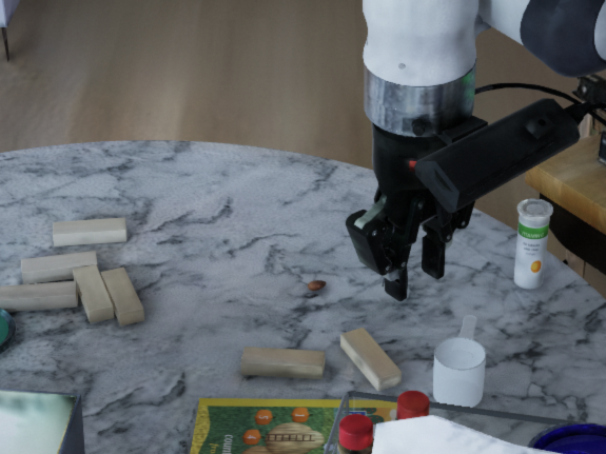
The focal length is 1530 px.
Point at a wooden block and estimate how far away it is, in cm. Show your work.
Location: (366, 354)
Opposite edges: (359, 368), (382, 349)
Size in pixels = sqrt((382 - 359)**2 + (368 - 349)**2) = 30 px
True size ~ 2.8 cm
Depth = focal length * true size / size in pixels = 1530 * 2.8 / 30 = 142.8 cm
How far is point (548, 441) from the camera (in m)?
1.123
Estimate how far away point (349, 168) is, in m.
1.689
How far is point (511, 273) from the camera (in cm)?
152.3
